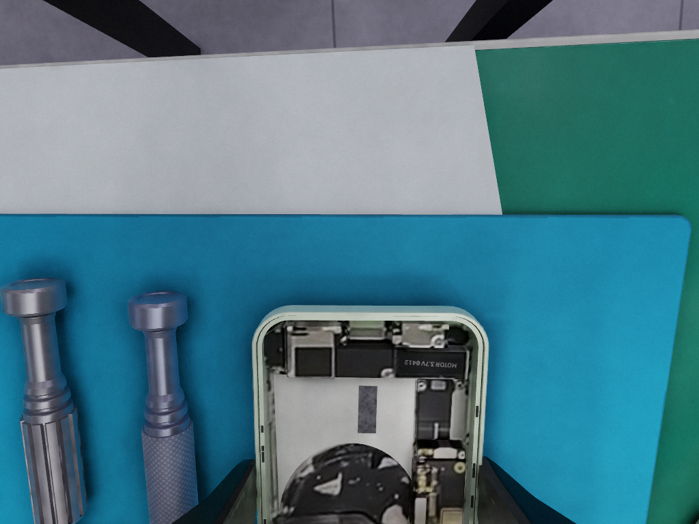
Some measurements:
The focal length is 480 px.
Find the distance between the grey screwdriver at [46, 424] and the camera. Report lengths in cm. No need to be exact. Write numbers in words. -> Fifteen centimetres.
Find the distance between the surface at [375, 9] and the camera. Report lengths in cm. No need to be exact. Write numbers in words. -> Eighty-three centimetres.
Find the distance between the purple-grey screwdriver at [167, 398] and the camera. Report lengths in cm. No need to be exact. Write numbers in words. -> Fifteen centimetres.
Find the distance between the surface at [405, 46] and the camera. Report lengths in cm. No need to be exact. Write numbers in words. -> Fifteen centimetres.
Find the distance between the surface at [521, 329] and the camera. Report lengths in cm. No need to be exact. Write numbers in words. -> Sixteen centimetres.
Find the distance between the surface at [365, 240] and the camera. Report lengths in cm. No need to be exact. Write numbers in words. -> Sixteen centimetres.
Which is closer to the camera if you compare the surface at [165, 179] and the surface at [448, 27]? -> The surface at [165, 179].
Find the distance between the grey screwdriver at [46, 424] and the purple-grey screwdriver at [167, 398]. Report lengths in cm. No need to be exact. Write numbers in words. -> Four centimetres.
